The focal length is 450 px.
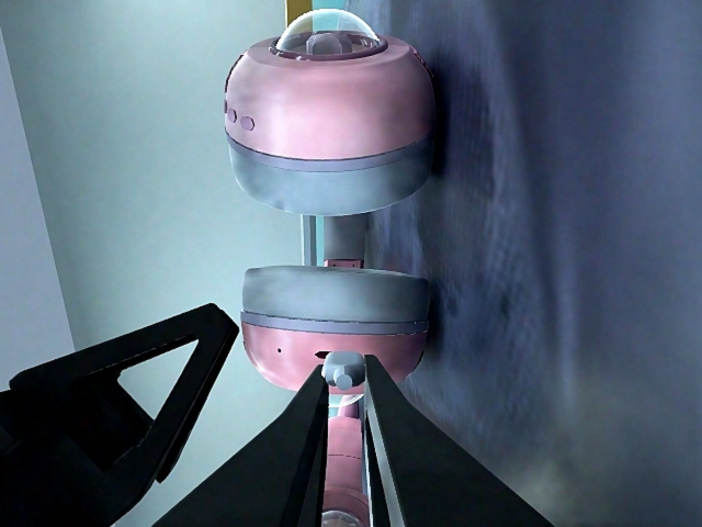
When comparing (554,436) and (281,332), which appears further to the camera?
(281,332)

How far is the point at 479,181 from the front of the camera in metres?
0.145

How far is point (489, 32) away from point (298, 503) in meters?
0.132

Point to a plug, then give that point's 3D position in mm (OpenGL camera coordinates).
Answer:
(353,373), at (1, -28, -112)

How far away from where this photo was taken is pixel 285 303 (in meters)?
0.172

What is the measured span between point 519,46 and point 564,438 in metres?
0.100

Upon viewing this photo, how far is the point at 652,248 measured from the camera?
3.15 inches

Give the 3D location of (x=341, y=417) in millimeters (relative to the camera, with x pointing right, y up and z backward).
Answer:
(-8, -132, -382)

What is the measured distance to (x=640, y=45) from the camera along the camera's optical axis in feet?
0.264

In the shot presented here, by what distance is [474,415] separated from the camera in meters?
0.161

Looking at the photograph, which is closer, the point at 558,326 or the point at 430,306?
the point at 558,326

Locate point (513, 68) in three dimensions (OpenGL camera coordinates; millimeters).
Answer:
(44, 53, -121)

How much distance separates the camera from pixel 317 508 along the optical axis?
10.6cm

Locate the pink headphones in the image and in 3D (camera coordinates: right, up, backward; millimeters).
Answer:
(299,107), at (-17, 51, -146)

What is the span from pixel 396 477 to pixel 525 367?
0.070 meters

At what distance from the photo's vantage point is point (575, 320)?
101 millimetres

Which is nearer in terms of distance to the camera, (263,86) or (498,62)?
(498,62)

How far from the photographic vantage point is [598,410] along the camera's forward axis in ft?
0.314

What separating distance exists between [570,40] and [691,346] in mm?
68
